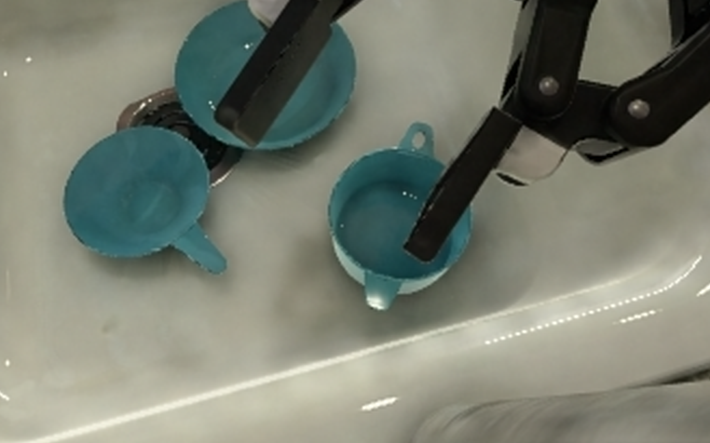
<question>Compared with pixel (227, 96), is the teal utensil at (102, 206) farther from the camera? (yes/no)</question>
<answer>yes</answer>
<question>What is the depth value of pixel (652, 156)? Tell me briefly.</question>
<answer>From the lens, pixel (652, 156) is about 26 centimeters away.</answer>
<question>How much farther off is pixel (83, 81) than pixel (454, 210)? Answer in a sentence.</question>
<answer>Along the viewing axis, pixel (83, 81) lies beyond pixel (454, 210) by 32 centimeters.</answer>
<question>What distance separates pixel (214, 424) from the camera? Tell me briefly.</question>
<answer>The distance from the camera to pixel (214, 424) is 17 centimeters.</answer>
